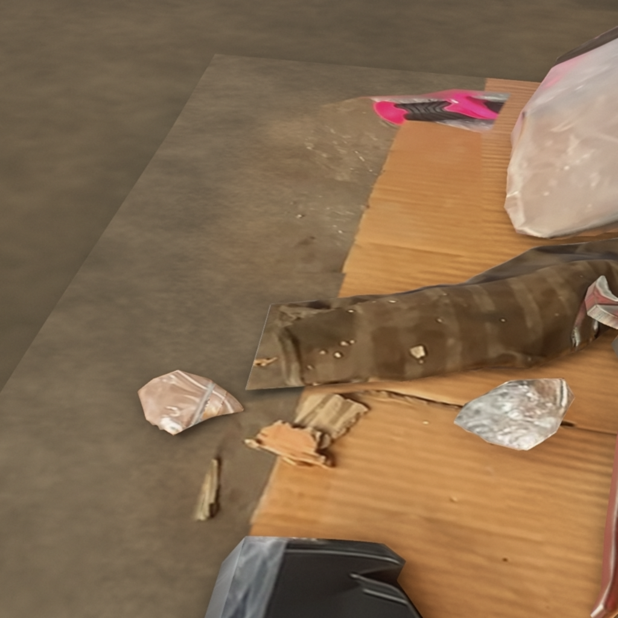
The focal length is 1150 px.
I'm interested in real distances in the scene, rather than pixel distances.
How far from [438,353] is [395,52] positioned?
55.9 centimetres

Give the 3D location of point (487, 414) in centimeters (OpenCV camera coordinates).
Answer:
(8.6, 5.1, 55.3)

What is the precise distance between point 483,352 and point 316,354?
3.55 inches

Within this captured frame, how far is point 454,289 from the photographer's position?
0.66 m

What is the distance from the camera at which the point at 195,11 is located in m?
1.19

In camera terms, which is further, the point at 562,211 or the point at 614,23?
the point at 614,23

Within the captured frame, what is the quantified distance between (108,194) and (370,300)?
0.825ft

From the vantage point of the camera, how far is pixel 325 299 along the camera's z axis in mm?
667

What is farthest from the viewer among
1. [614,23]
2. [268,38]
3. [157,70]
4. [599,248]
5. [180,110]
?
[614,23]

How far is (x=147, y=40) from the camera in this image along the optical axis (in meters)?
1.11

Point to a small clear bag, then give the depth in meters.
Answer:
[200,395], 0.573 meters

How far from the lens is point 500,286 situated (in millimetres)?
666

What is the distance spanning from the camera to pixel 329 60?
107.9 centimetres

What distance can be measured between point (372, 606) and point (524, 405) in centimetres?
15.8

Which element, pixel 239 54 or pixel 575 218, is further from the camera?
pixel 239 54

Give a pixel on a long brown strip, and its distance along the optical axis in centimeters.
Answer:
(546, 319), 63.7 centimeters

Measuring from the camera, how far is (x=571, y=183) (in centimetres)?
75.5

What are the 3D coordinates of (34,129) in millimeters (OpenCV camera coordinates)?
(-219, -143, 913)

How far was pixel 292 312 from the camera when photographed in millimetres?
652
